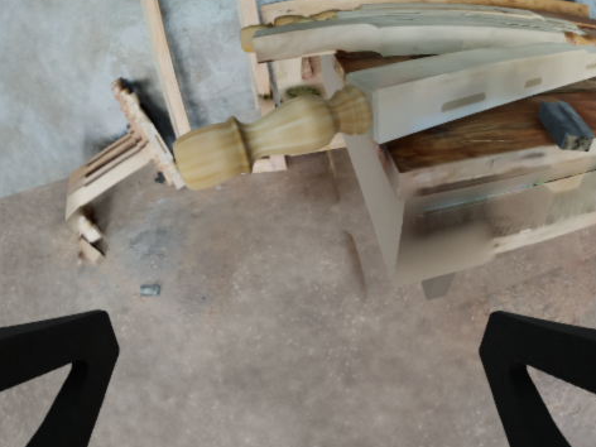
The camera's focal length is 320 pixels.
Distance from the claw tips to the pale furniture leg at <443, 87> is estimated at 13.8 in.
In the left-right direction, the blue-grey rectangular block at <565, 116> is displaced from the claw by 13.7 in to the right.
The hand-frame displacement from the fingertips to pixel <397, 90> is 4.0 in to the right, 3.4 in up and 10.6 in forward.
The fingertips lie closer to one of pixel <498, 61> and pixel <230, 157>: pixel <230, 157>.
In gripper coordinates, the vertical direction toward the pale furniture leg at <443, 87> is up.
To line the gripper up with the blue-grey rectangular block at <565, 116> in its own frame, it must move 3.2 in up.
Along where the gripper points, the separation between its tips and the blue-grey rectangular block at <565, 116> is 10.5 in.
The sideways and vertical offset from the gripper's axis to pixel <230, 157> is 2.6 in to the left and 0.8 in up.
